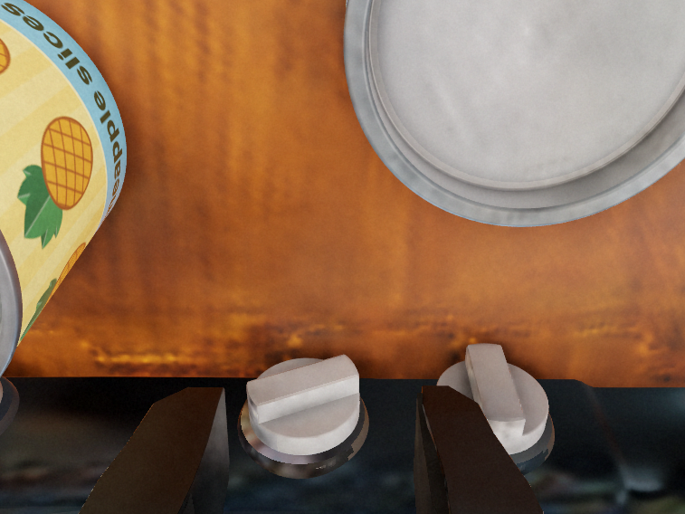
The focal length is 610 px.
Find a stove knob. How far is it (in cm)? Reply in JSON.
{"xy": [309, 398], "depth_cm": 15.1}
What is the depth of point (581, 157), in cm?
11.5
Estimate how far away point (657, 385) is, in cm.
17.9
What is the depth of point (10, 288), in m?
0.09
